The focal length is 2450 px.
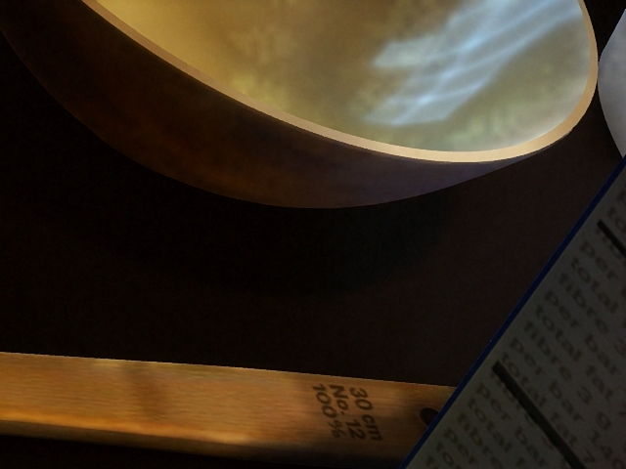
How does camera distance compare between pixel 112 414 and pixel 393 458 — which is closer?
pixel 112 414

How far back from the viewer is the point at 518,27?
591 millimetres

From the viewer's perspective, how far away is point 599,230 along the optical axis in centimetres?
40.5

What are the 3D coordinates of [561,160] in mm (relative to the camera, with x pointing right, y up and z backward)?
(66, 20, -652)

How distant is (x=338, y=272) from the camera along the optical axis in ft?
1.86

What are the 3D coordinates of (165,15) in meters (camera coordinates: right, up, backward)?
(-0.036, 0.054, -0.599)

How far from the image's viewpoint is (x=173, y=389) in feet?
1.62

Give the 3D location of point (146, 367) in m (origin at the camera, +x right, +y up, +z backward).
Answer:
(-0.034, -0.027, -0.495)

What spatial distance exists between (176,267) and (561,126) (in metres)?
0.09

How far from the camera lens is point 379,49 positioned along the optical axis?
0.60 meters

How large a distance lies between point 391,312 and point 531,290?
0.15m

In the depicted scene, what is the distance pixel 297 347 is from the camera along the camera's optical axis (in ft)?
1.76

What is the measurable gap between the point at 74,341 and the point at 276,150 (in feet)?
0.19

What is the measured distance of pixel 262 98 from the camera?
59.3 cm

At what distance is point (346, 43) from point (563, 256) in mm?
206

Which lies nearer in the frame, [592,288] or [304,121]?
[592,288]

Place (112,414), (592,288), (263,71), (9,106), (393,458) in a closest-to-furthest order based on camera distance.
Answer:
(592,288) → (112,414) → (393,458) → (9,106) → (263,71)

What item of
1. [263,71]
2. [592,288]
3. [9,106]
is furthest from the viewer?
[263,71]

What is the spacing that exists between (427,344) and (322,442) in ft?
0.21

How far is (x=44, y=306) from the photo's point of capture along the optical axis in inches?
19.95

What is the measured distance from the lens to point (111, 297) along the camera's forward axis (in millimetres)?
519

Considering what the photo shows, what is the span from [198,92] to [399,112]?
0.373 ft

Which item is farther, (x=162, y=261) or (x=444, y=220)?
(x=444, y=220)
